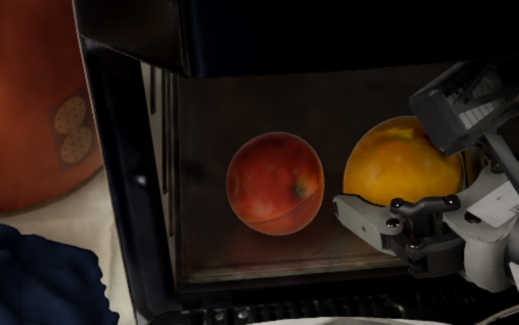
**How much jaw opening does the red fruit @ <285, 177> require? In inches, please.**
About 2.5 inches.

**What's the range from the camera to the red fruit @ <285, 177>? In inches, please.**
Close to 31.3 inches.

